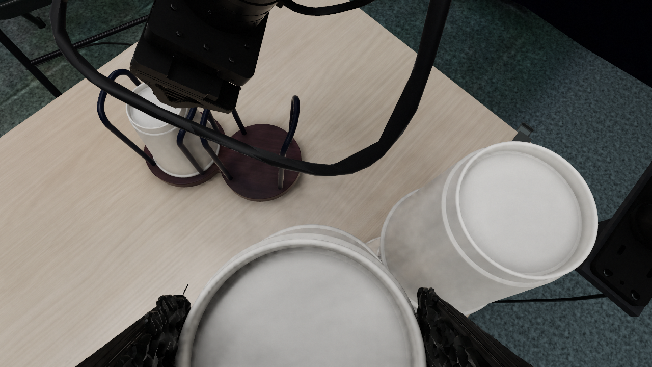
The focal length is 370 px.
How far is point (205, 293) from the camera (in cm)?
9.0
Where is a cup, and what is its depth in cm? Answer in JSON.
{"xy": [533, 215], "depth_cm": 16.0}
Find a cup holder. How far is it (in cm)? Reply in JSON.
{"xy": [252, 181], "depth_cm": 48.4}
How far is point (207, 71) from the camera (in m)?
0.239
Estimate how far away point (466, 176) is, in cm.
16.5
